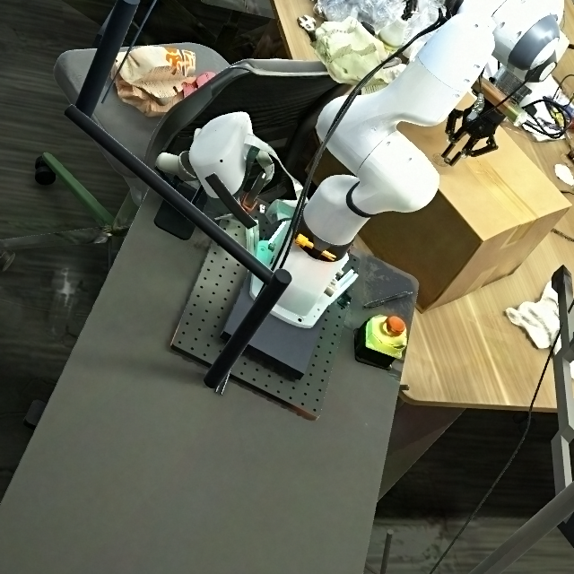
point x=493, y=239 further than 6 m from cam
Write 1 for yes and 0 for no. 0
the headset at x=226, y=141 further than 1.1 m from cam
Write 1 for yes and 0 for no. 1
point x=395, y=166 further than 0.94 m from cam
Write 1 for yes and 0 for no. 1
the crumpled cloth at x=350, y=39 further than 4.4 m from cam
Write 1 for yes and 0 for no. 0
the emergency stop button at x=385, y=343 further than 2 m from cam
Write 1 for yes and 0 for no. 1
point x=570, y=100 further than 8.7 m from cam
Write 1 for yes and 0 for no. 0
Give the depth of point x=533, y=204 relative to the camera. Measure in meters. 2.86 m
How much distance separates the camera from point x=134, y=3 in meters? 1.96 m
